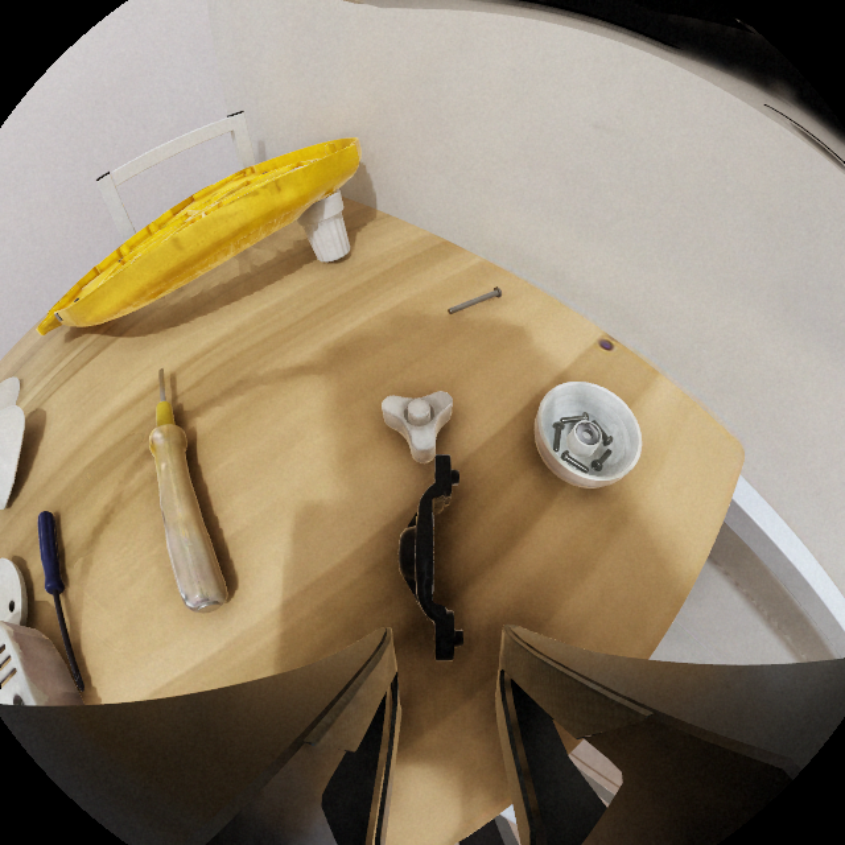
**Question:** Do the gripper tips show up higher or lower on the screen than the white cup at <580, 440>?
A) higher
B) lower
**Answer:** B

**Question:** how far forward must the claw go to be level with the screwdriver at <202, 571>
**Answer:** 1.0 cm

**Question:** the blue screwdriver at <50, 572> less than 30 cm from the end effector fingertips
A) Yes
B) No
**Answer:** A

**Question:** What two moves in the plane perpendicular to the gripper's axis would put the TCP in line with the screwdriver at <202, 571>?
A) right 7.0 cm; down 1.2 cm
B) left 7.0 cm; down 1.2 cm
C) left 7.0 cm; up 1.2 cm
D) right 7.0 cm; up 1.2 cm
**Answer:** C

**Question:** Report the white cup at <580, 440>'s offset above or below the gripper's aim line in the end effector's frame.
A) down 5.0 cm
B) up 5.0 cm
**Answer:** B

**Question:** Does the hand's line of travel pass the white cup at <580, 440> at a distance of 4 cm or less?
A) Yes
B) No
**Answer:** B

